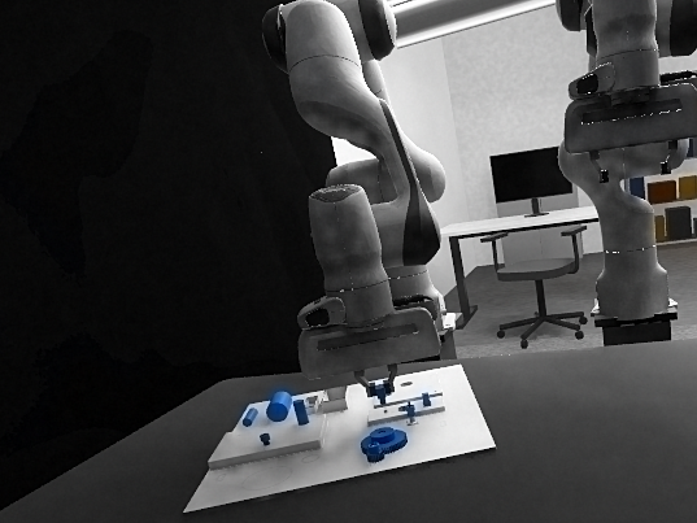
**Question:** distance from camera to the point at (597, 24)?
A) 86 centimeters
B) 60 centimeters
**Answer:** A

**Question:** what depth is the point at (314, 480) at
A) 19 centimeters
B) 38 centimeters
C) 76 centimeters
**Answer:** C

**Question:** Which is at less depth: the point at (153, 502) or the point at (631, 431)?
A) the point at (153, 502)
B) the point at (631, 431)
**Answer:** B

